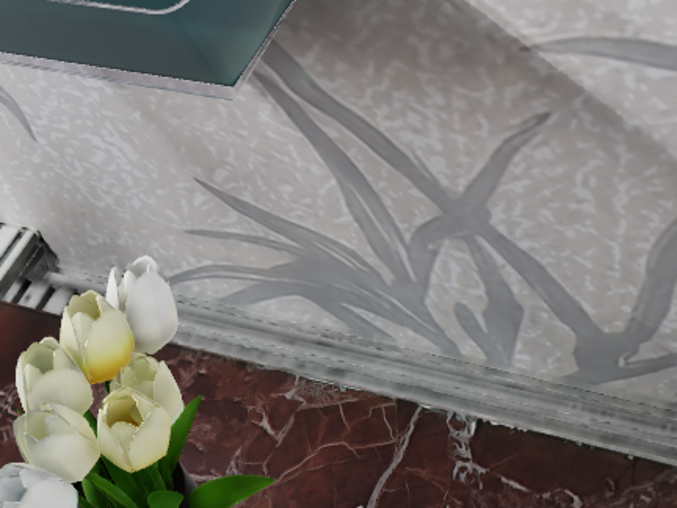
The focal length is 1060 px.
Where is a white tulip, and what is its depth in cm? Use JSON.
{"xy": [27, 504], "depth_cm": 45.5}
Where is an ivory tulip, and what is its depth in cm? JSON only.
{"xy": [46, 442], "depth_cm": 46.3}
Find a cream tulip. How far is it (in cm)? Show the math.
Position in the image: (88, 330)
Endpoints: (62, 315), (128, 363)
Apparent size = √((128 - 62)² + (363 - 315)²) = 82 px
Actual size ≈ 3.9 cm
Distance = focal length × actual size / apparent size = 1060 × 3.9 / 82 = 50.4 cm
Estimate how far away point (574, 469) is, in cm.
73.6
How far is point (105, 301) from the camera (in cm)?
49.2
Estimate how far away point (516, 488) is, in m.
0.739
